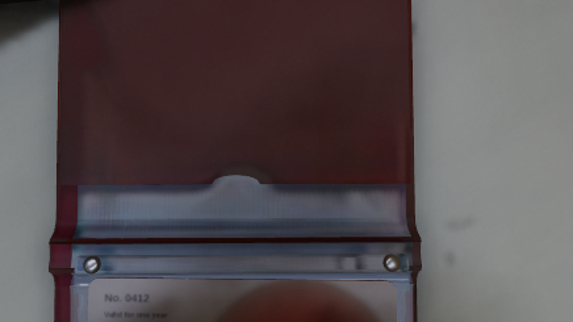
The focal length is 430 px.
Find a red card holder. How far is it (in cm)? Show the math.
Position in the image: (218, 93)
Edge pixels: (56, 187), (415, 187)
Size in pixels = 415 - 56 = 359 px
True size ≈ 10.7 cm
Depth = focal length * true size / size in pixels = 430 * 10.7 / 359 = 12.8 cm
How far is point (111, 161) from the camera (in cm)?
12.8
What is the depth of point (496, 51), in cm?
13.4
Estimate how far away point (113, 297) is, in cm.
11.9
